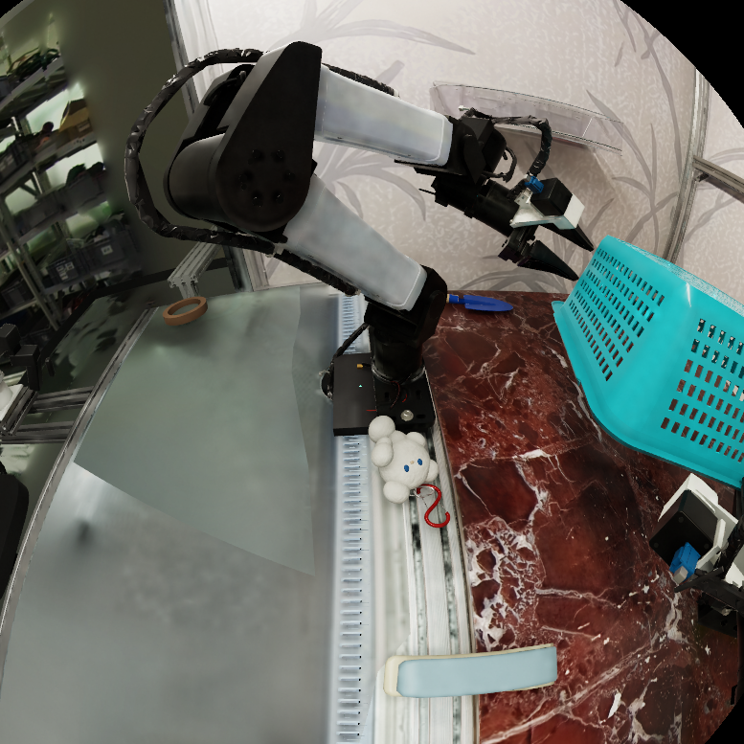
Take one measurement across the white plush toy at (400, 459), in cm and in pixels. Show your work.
Real size ≈ 8.8 cm
Endpoints: (380, 416), (414, 488)
Apparent size = √((414 − 380)² + (488 − 416)²) = 80 px
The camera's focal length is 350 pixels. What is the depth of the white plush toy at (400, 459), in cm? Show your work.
Depth = focal length × real size ÷ apparent size = 350 × 8.8 ÷ 80 = 38.5 cm
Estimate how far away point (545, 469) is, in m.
0.357
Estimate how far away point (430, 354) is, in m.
0.513
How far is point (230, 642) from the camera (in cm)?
28.0
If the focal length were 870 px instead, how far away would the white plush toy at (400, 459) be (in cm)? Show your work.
Depth = focal length × real size ÷ apparent size = 870 × 8.8 ÷ 80 = 95.7 cm
